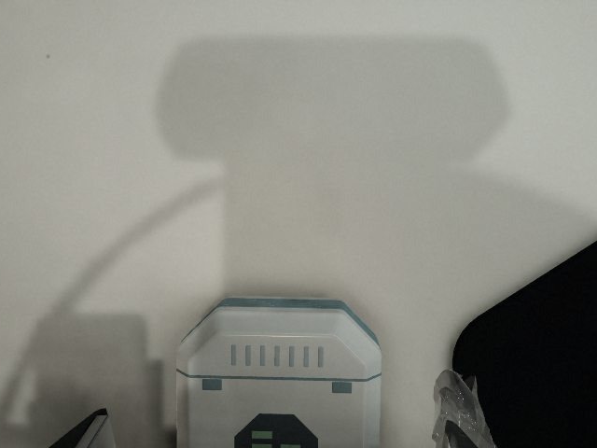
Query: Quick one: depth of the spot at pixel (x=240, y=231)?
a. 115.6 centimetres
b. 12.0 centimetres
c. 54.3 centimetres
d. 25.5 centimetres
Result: b
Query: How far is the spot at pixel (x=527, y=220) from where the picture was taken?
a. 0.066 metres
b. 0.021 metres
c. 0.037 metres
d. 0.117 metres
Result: d
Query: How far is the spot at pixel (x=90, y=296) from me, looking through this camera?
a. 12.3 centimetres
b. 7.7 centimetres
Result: a
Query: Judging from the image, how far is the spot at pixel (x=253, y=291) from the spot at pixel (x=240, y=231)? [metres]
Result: 0.015 metres
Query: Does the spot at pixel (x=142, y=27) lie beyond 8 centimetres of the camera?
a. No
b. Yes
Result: b
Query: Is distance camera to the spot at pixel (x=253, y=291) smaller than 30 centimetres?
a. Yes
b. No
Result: a
